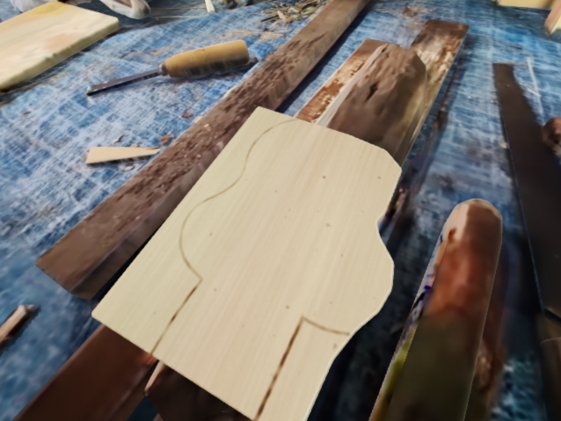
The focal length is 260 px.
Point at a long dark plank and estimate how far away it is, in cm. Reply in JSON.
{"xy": [143, 190], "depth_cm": 24.1}
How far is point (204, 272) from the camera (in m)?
0.155
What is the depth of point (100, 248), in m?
0.209
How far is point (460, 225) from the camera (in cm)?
19.3
